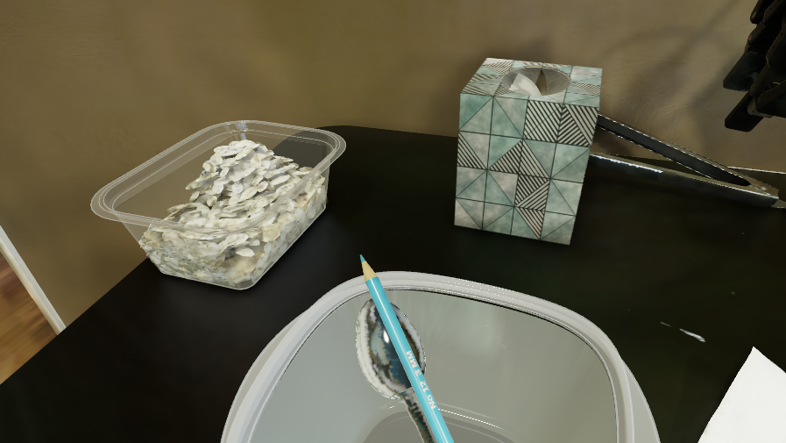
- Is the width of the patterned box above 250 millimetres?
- no
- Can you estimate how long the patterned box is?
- Estimated 165 millimetres.
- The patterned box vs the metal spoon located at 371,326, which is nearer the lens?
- The metal spoon, I think.
